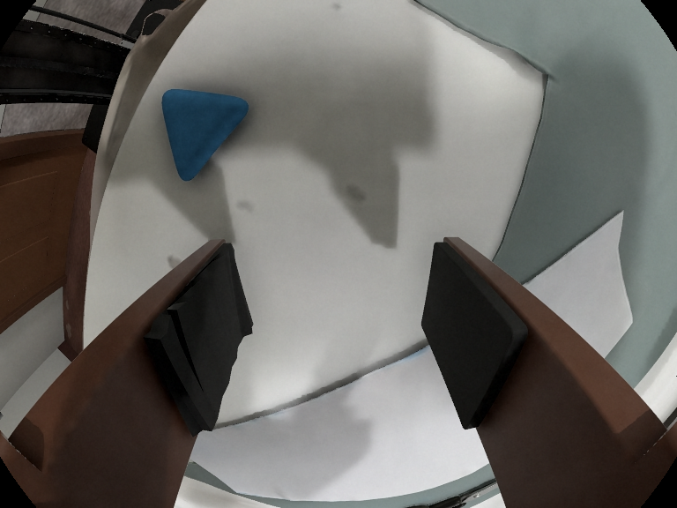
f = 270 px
Q1. the point at (427,363) or the point at (340,434) nearer to camera
A1. Comparing the point at (427,363) and the point at (340,434), the smaller distance from the camera belongs to the point at (427,363).

Q2. the point at (567,240) or the point at (636,326) nearer to camera
A2. Comparing the point at (567,240) and the point at (636,326), the smaller distance from the camera belongs to the point at (567,240).

Q3. the point at (516,371) or the point at (569,213) nearer to camera
A3. Comparing the point at (516,371) and the point at (569,213), the smaller distance from the camera belongs to the point at (516,371).

Q4. What's the range from the camera to the point at (373,499)?
A4. In this image, the depth of the point at (373,499) is roughly 0.185 metres.

